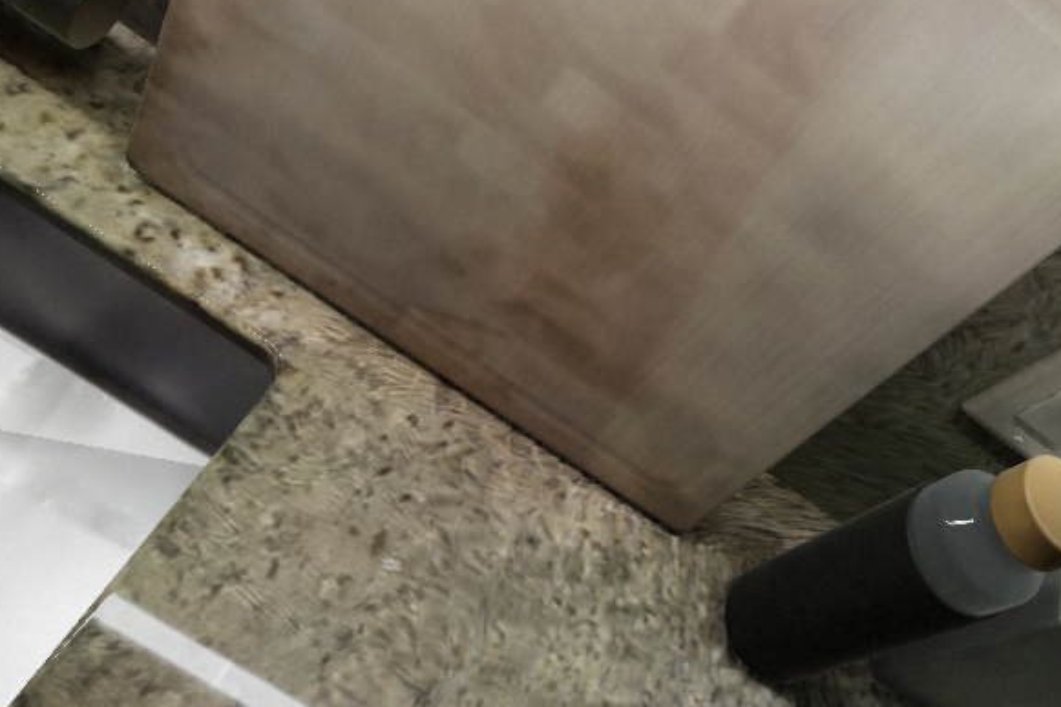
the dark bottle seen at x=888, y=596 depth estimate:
19 in
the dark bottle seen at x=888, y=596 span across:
3 in
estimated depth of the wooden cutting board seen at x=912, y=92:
15 in
